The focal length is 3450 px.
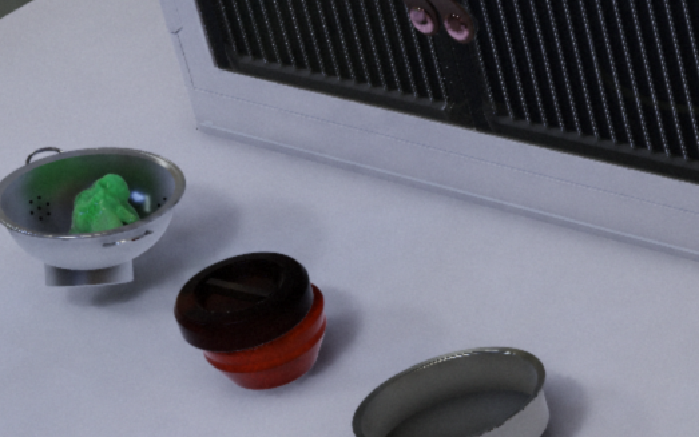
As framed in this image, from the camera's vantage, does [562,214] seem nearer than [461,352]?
No

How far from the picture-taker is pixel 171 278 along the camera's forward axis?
5.921ft

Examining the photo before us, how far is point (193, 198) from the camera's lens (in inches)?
73.80

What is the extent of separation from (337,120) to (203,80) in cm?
10.5

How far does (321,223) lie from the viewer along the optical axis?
1.814 metres

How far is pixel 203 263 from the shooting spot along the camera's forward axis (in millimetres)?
1809

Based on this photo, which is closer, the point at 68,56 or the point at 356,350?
the point at 356,350

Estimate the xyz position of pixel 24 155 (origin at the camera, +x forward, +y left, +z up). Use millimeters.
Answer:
(1970, 186, 36)

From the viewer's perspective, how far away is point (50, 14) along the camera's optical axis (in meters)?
2.128

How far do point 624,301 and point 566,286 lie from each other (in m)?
0.038

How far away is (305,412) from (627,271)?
0.575 feet

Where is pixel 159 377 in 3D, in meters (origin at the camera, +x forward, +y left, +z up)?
(1.722, 0.095, -0.079)

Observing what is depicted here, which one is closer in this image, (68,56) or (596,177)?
(596,177)

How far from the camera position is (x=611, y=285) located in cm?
168.8

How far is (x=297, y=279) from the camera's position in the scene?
1672 millimetres

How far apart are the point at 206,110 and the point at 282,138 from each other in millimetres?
60

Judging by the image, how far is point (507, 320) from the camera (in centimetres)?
168.5
